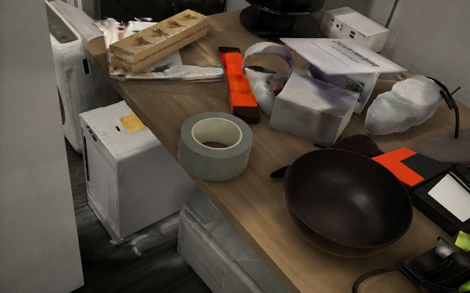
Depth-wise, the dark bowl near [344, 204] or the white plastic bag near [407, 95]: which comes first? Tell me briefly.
The dark bowl, it seems.

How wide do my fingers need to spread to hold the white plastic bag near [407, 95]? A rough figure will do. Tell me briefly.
8 cm

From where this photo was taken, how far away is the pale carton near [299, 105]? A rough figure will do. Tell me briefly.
The pale carton near [299, 105] sits about 73 cm away.

